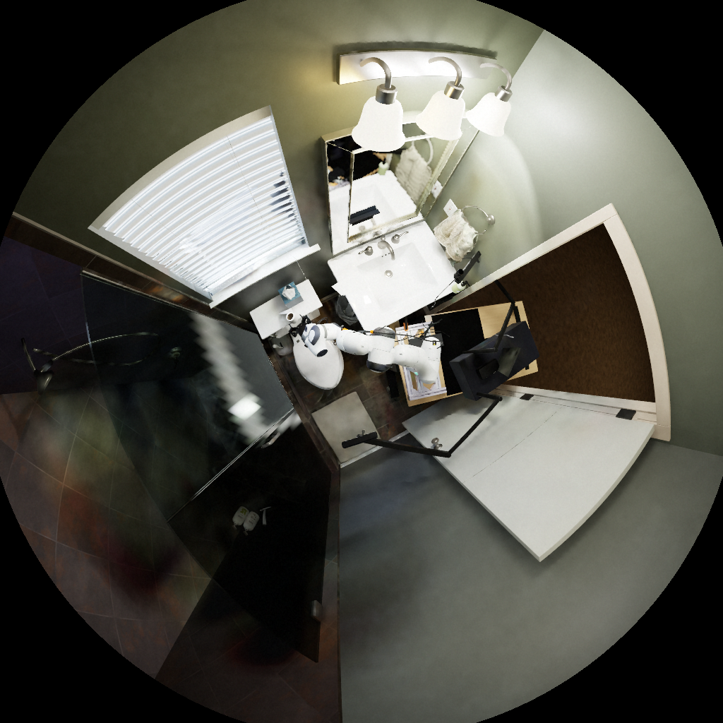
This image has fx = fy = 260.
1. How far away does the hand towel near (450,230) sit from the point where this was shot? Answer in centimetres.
Approx. 130.9 centimeters
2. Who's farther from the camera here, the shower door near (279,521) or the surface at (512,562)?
The shower door near (279,521)
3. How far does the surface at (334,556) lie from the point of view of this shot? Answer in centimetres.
Approx. 110.3 centimeters
